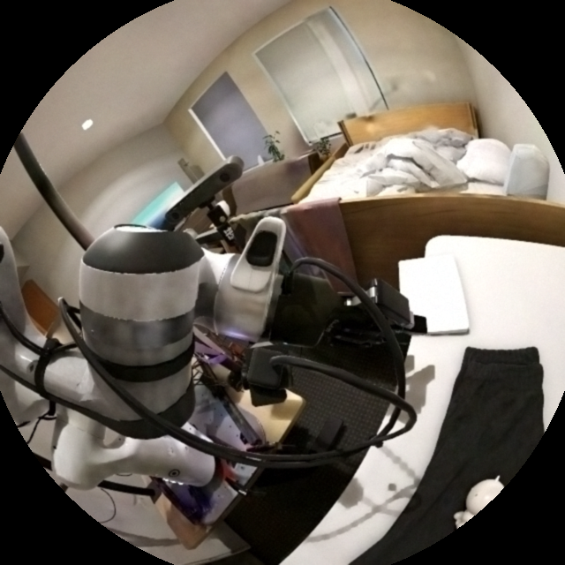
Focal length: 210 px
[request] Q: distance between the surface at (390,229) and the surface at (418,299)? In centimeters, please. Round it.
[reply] Looks like 28 cm.
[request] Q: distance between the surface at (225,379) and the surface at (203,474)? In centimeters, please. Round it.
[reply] Looks like 33 cm.
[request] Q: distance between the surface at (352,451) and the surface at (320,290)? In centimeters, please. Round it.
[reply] Looks like 14 cm.
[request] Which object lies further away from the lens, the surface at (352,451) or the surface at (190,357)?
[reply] The surface at (190,357).
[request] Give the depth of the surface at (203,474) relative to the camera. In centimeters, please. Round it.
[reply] Roughly 34 cm from the viewpoint.
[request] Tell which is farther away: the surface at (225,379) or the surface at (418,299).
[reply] The surface at (225,379) is more distant.
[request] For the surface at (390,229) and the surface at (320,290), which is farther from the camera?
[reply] The surface at (390,229) is further.
